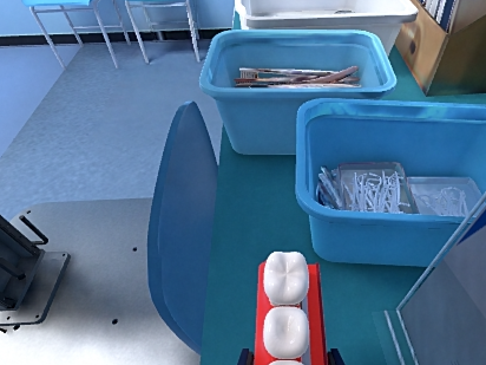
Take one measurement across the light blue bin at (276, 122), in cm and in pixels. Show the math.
Physical span ≈ 21.0 cm
Edges: (204, 92), (391, 92)
Span in pixels = 391 - 204 = 187 px
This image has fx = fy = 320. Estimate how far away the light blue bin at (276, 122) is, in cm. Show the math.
Distance from the camera = focal length × physical span / span in pixels = 320 × 21.0 / 187 = 35.9 cm
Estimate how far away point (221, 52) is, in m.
0.442
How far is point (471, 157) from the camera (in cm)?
37.3
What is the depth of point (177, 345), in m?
0.649
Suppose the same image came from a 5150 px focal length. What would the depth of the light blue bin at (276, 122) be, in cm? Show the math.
Distance from the camera = focal length × physical span / span in pixels = 5150 × 21.0 / 187 = 578.3 cm
